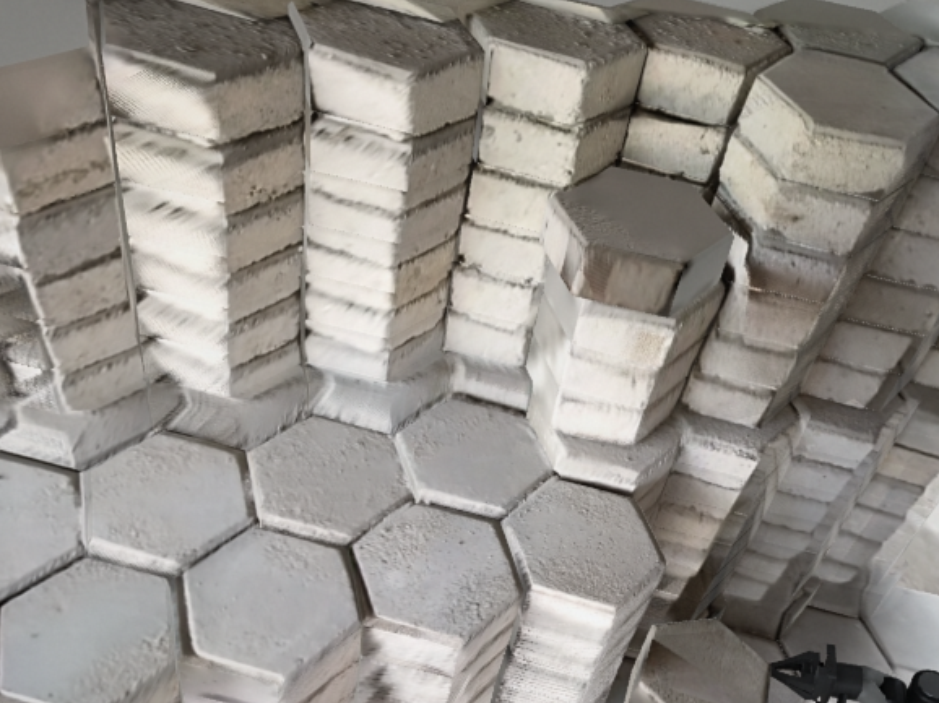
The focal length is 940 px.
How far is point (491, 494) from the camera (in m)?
1.220
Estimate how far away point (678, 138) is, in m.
1.155
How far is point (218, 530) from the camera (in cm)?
112.9
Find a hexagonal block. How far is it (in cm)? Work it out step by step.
Location: (679, 702)
Endpoints: (633, 681), (768, 697)
Size in the image = √((768 - 633)² + (697 - 681)²) = 136 px
True size ≈ 20.7 cm
Depth = focal length · true size / size in the image = 940 · 20.7 / 136 = 143.1 cm
